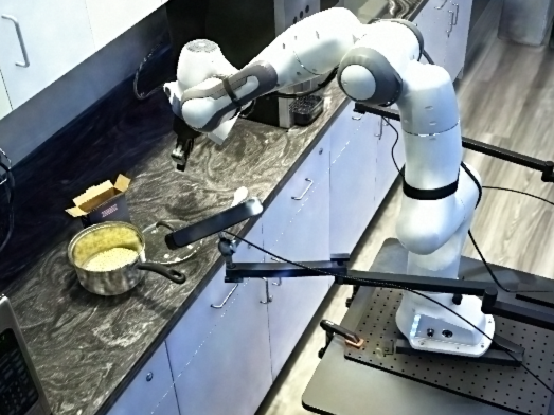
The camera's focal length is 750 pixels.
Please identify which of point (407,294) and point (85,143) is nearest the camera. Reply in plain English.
Between point (407,294) and point (85,143), the lens is nearest to point (407,294).
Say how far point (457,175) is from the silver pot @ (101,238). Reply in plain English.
Taking depth into account, point (457,175) and the silver pot @ (101,238) are 0.88 m apart.
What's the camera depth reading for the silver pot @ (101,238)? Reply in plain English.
Measured from the camera, the silver pot @ (101,238) is 1.84 m away.
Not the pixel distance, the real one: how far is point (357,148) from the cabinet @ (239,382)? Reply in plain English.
Measured in 3D, the distance from point (357,148) to the cabinet @ (239,382) is 0.97 m.
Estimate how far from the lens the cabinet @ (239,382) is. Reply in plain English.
The cabinet @ (239,382) sits 2.23 m from the camera.
